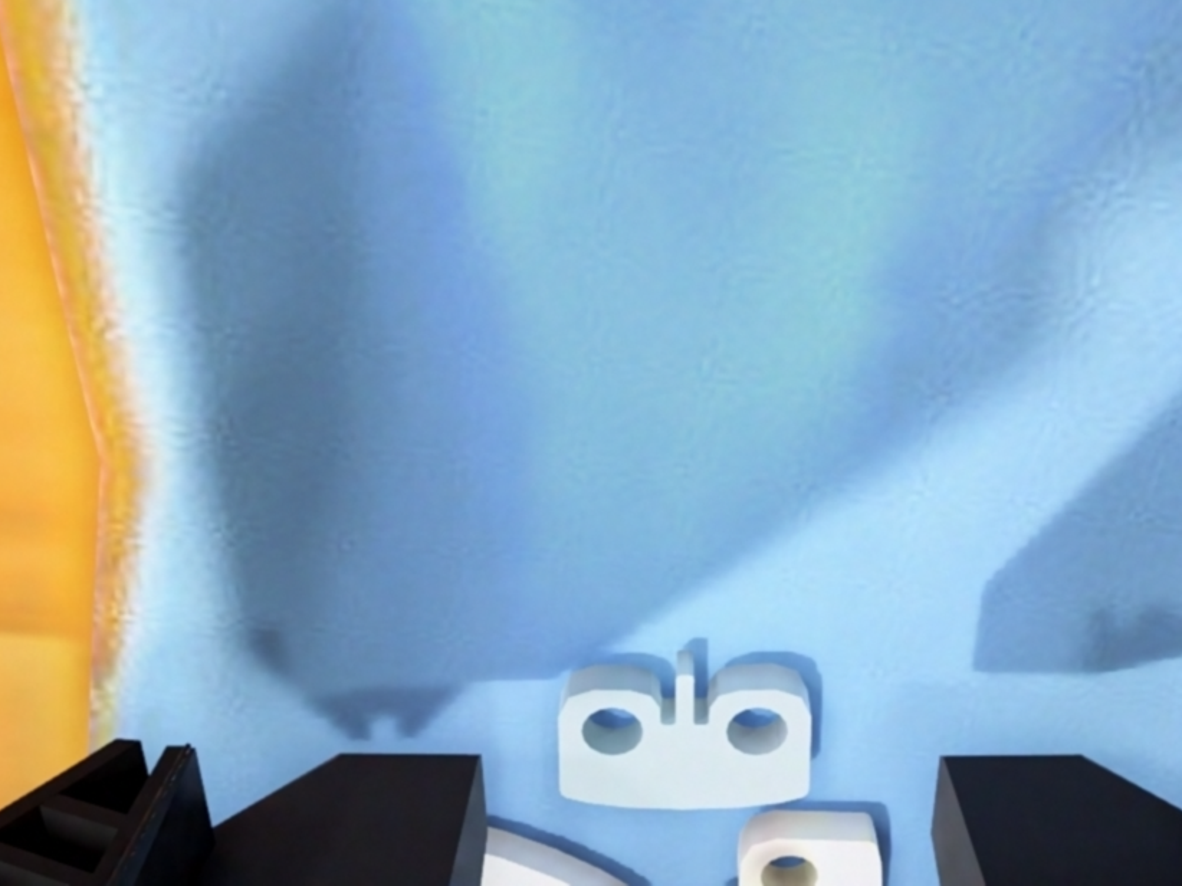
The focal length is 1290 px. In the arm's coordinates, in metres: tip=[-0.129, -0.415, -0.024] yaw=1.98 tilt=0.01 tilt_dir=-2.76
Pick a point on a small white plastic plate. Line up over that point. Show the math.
Small white plastic plate: at (676, 732)
Going straight down, the gripper lands at: (705, 686)
Offset right in the image ≈ -0.002 m
Offset up in the image ≈ -0.001 m
Image right, in the arm's axes = (cos(yaw), sin(yaw)) = (cos(1.98), sin(1.98)) = (-0.398, 0.917)
Image up, in the arm's axes = (-sin(yaw), cos(yaw)) = (-0.917, -0.398)
Move = offset right * image right + offset up * image up = -0.002 * (-0.398, 0.917) + (-0.001) * (-0.917, -0.398) = (0.002, -0.001) m
Target = tip + move = (-0.129, -0.415) + (0.002, -0.001) = (-0.127, -0.416) m
Length of the move = sqrt(0.002^2 + (-0.001)^2) = 0.002 m
Lined up already (within 0.02 m)? 0.002 < 0.02, so yes
